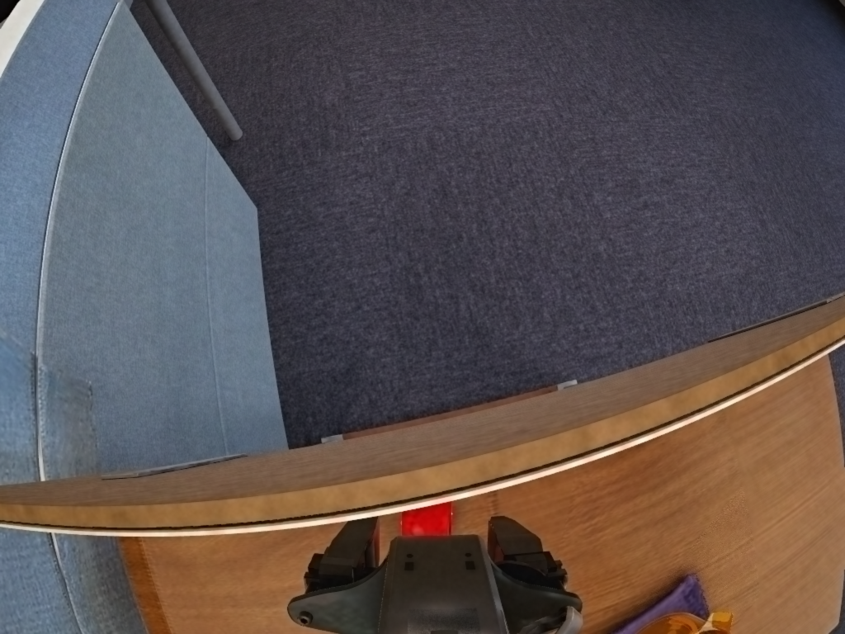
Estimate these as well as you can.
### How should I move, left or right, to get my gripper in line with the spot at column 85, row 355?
Left.

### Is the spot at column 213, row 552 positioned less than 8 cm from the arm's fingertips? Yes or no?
No.

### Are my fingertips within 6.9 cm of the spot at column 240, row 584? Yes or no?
No.

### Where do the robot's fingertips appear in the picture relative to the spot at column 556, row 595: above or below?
Above.

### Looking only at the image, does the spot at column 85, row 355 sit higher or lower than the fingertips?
Higher.

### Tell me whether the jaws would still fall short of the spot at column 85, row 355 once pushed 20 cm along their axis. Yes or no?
No.

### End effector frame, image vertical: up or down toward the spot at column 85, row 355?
Up.

